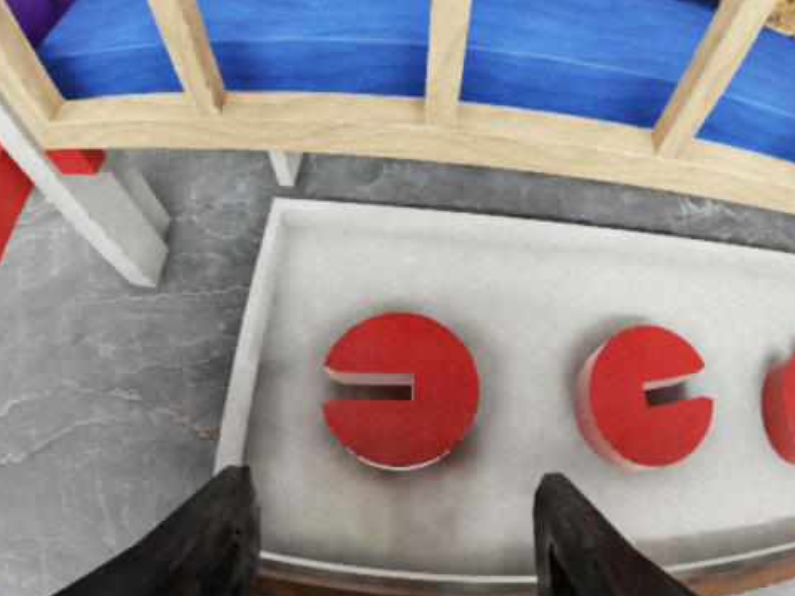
> Work out how far the gripper fingertips are from the weight at pixel [444, 397]. I need it in cm.
about 3.8 cm
> Pixel [173, 79]: offset from the fingertips, in the hand frame (cm)?
left: 5.5 cm, up: 8.4 cm, forward: 4.8 cm
> How far does pixel [256, 370] sit from the gripper fingertips (cm)?
about 6.8 cm
